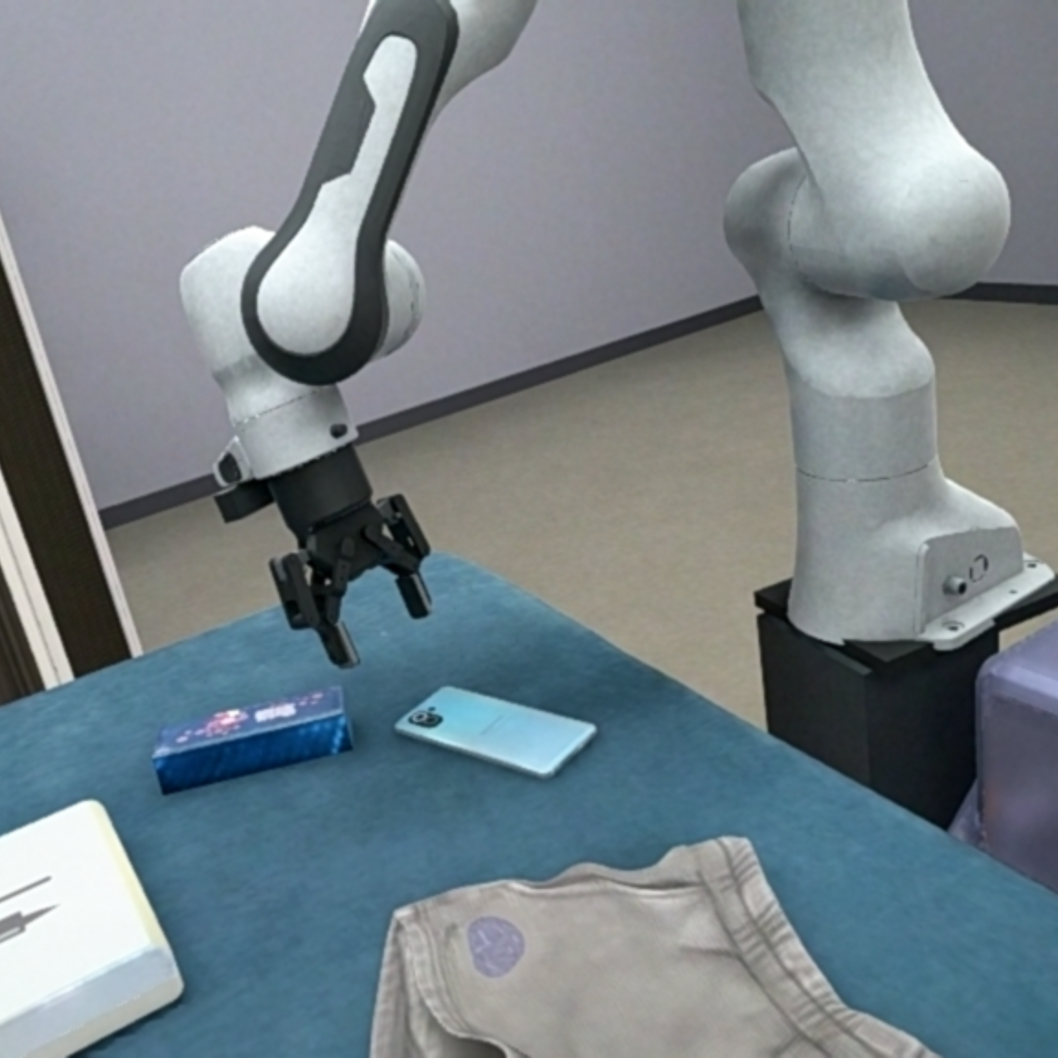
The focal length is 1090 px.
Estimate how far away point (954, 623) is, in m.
0.885
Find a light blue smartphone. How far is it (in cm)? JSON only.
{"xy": [524, 728], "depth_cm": 87.2}
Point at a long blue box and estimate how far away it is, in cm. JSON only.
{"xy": [298, 726], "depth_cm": 89.3}
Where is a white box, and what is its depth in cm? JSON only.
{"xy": [52, 900], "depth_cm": 71.5}
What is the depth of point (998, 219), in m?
0.720
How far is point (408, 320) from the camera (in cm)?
79.5
